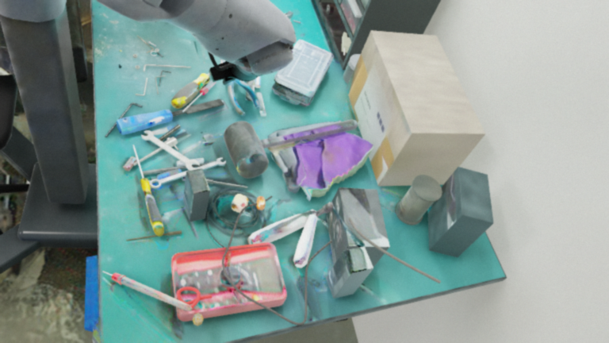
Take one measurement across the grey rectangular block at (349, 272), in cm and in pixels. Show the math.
Actual size ≈ 5.7 cm
Endpoints: (336, 262), (362, 283)
Size in pixels = sqrt((362 - 336)^2 + (283 - 262)^2) = 33 px
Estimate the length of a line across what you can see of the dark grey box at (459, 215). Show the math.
Actual size ≈ 16.8 cm
Endpoints: (458, 166), (461, 253)
Size in pixels = sqrt((461 - 458)^2 + (253 - 166)^2) = 87 px
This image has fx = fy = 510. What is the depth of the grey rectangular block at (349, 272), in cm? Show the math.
Distance = focal length * actual size / size in pixels = 510 * 5.7 / 33 = 88.1 cm
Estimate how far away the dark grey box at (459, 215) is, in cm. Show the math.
Distance = focal length * actual size / size in pixels = 510 * 16.8 / 87 = 98.5 cm
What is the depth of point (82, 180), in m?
1.43
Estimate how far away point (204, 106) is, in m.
1.06
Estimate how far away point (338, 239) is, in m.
0.90
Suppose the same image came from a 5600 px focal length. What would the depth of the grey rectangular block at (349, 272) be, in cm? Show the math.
Distance = focal length * actual size / size in pixels = 5600 * 5.7 / 33 = 967.3 cm
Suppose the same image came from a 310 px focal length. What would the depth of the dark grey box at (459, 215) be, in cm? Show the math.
Distance = focal length * actual size / size in pixels = 310 * 16.8 / 87 = 59.9 cm
